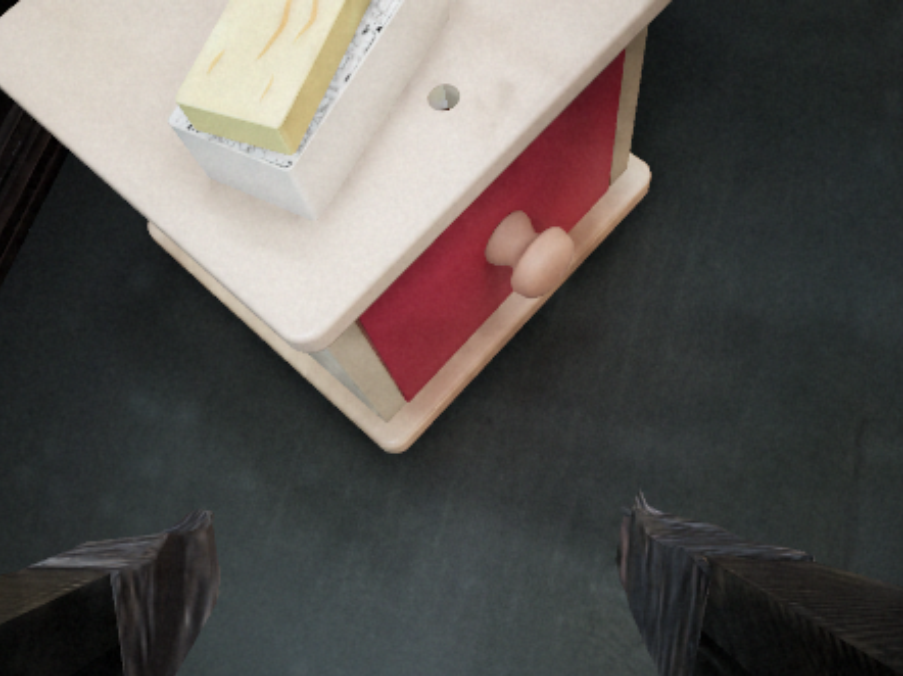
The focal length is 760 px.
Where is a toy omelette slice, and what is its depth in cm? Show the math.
Location: (256, 47)
Endpoints: (212, 29), (328, 87)
Span in the image = √((328 − 212)² + (87 − 29)²) = 130 px
Actual span ≈ 2.7 cm
Depth = focal length × actual span ÷ span in the image = 760 × 2.7 ÷ 130 = 15.8 cm
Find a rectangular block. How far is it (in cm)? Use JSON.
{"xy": [358, 76], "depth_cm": 17.4}
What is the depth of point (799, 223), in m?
0.291
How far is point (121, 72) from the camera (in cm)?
21.0
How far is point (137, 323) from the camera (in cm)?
31.2
